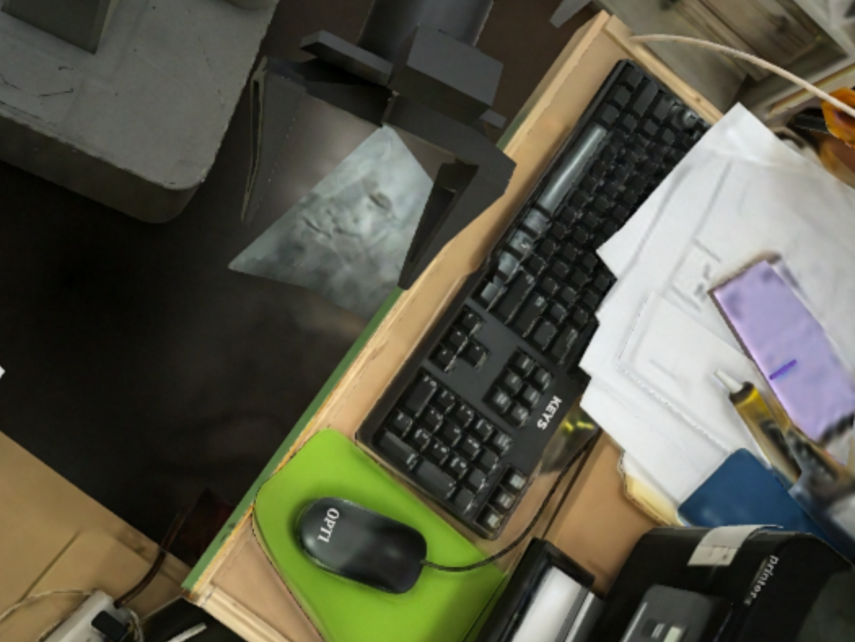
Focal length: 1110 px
**what's the real distance the papers seen at <714, 220> to the light purple slab seen at <767, 339>
Give it in inches.**
4.6

**Whats the length of the light purple slab seen at <767, 339>
Give it in inches.**
7.2

**Can you tell how far the papers seen at <714, 220> is from the camera, in inches?**
38.9

